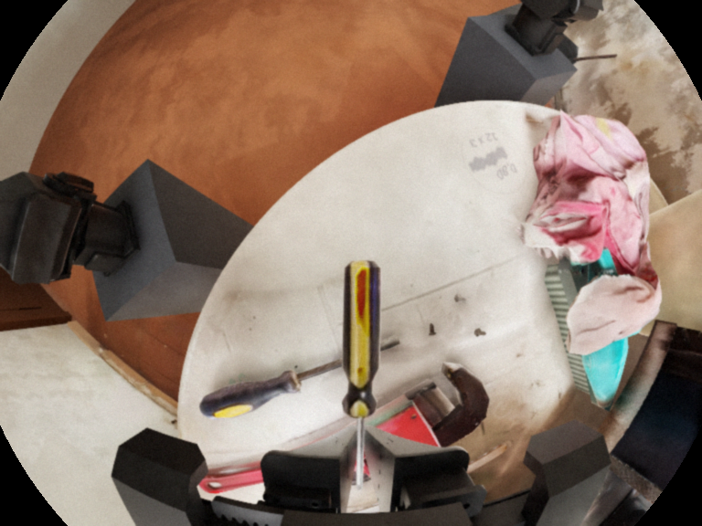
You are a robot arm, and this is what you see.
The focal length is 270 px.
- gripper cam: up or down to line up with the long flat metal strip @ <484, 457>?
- Down.
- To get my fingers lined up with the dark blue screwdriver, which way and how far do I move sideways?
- Probably 0.080m left.
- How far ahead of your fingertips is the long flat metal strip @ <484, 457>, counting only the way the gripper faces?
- 0.052m in the pointing direction.
